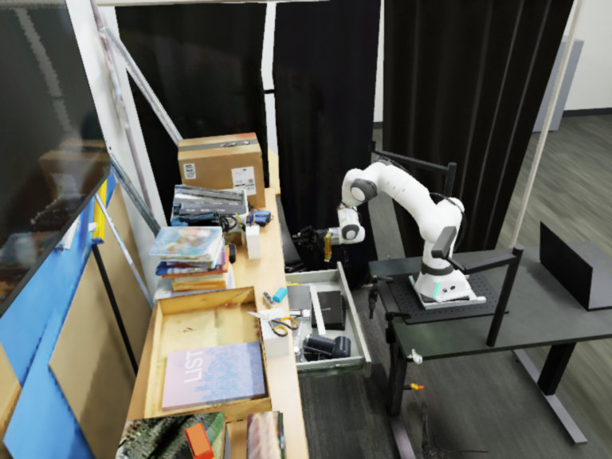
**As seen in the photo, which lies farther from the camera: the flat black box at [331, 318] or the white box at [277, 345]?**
flat black box

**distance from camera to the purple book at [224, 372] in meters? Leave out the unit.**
1.39

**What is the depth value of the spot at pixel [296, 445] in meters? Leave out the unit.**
1.21

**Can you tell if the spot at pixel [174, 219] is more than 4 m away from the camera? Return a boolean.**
false

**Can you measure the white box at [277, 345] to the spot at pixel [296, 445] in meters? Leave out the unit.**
0.32

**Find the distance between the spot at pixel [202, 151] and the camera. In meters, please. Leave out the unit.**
2.14

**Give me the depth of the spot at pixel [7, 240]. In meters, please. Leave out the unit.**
1.04

